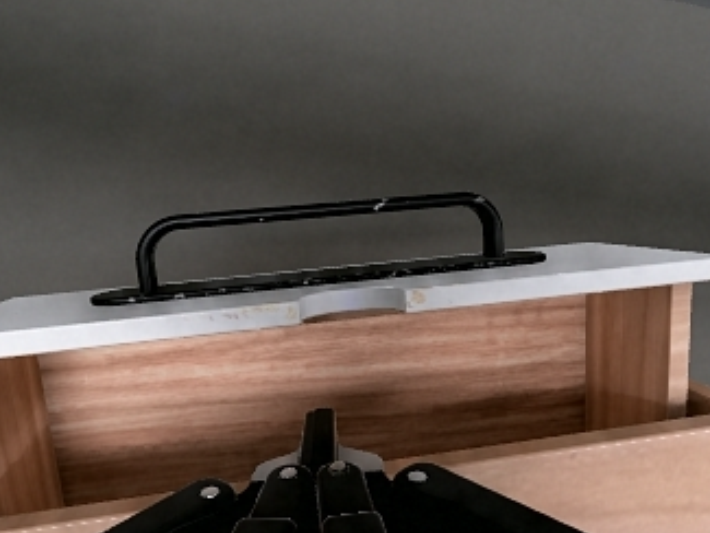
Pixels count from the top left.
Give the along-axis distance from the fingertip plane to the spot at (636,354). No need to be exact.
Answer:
8cm
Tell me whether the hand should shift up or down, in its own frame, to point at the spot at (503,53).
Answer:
up
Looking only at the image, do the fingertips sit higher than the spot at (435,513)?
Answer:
yes
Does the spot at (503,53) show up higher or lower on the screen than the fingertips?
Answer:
higher
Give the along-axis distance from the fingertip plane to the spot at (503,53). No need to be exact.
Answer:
24cm
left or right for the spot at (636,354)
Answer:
right
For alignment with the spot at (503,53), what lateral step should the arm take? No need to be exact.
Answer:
13cm right
